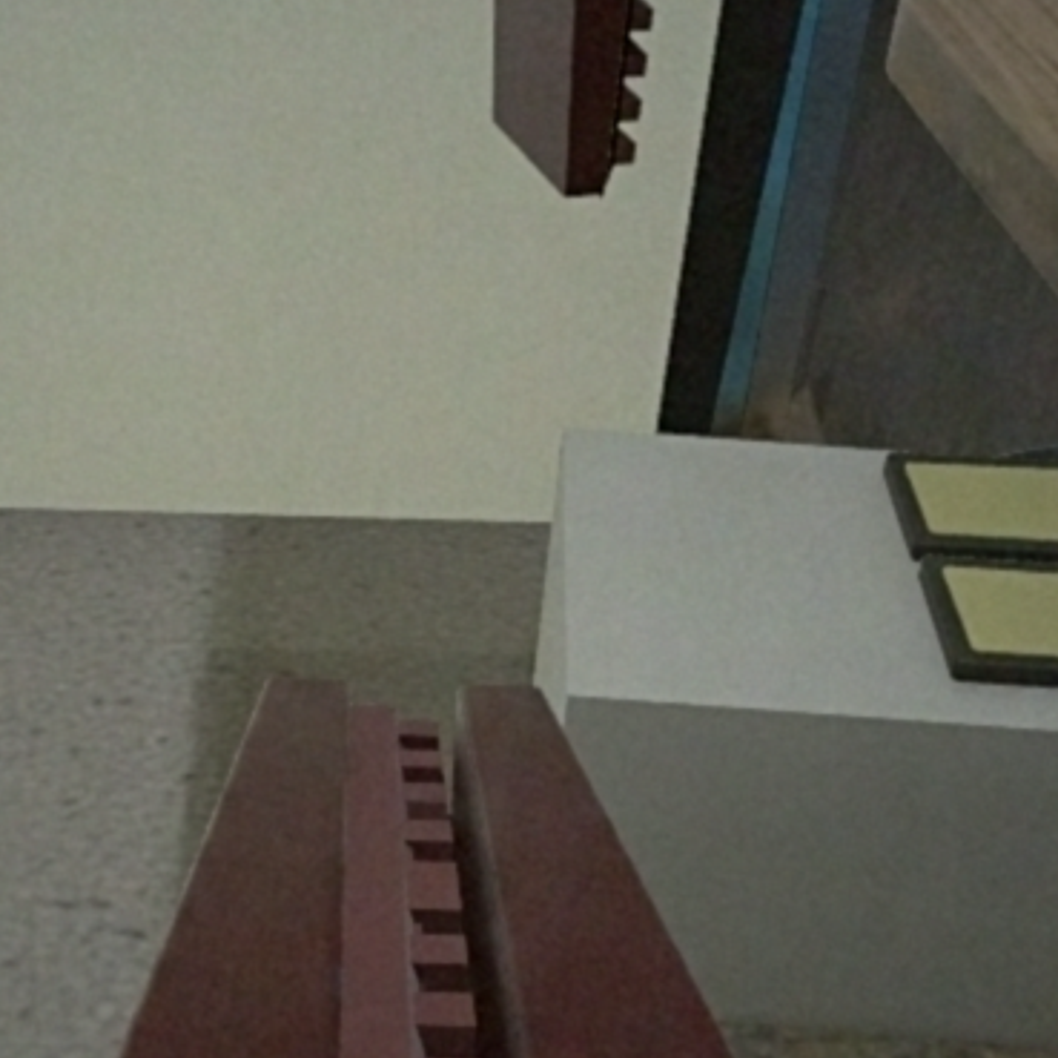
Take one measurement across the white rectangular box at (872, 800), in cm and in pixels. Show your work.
Real span ≈ 47.4 cm
Opposite edges: (854, 1031), (901, 453)
Span in pixels = √((901 − 854)² + (1031 − 453)²) = 580 px
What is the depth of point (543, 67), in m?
0.156
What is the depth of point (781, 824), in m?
1.228
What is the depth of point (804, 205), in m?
1.841
